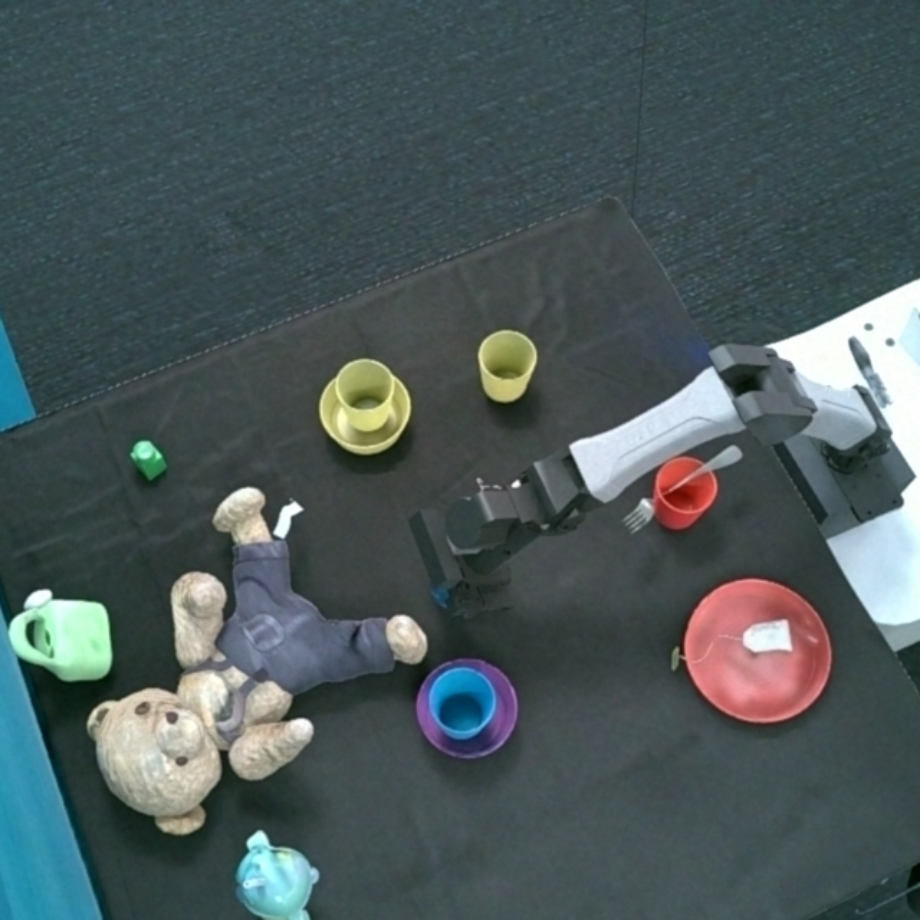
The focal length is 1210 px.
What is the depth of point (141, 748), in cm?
135.3
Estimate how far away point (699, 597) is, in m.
1.560
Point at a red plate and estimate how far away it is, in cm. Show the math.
Pixel: (776, 689)
Edge pixels: (704, 598), (809, 704)
Apparent size = √((809 − 704)² + (704 − 598)²) = 149 px
True size ≈ 17.9 cm
Depth = focal length × true size / apparent size = 1210 × 17.9 / 149 = 145.4 cm
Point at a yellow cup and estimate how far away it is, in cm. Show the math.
Pixel: (508, 364)
Edge pixels: (507, 330), (507, 401)
Apparent size = 401 − 330 = 71 px
True size ≈ 9.6 cm
Depth = focal length × true size / apparent size = 1210 × 9.6 / 71 = 163.6 cm
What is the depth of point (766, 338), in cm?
237.2
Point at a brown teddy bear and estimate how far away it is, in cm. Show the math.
Pixel: (222, 706)
Edge pixels: (132, 807), (305, 600)
Apparent size = √((305 − 132)² + (807 − 600)²) = 270 px
True size ≈ 30.5 cm
Depth = focal length × true size / apparent size = 1210 × 30.5 / 270 = 136.7 cm
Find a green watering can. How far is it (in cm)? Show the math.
Pixel: (59, 646)
Edge pixels: (10, 623), (110, 649)
Apparent size = √((110 − 10)² + (649 − 623)²) = 103 px
True size ≈ 12.5 cm
Depth = focal length × true size / apparent size = 1210 × 12.5 / 103 = 146.8 cm
